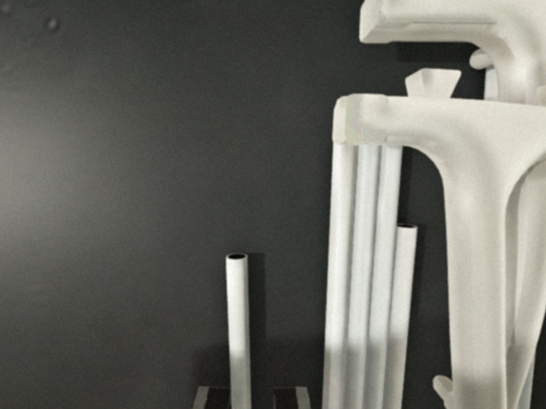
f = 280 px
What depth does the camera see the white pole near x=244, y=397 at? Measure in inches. 5 in
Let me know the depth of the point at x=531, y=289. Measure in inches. 4 in
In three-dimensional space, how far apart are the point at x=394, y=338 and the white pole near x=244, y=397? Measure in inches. 3 in
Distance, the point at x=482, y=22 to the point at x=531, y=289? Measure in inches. 4 in
